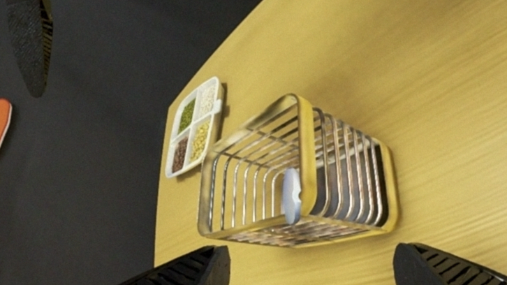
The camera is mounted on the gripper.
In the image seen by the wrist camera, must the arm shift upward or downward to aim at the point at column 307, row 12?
up
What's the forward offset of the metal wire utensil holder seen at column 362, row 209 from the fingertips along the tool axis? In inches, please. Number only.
3.5
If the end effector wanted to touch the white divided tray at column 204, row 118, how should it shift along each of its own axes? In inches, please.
5.6 left / 2.6 down / 15.5 forward
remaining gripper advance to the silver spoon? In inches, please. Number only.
0.6
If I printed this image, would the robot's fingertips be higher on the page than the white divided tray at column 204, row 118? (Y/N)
N
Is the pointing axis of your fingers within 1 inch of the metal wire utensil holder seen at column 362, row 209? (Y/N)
N
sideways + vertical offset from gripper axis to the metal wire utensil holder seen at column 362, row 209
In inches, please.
1.4 right / 1.6 down
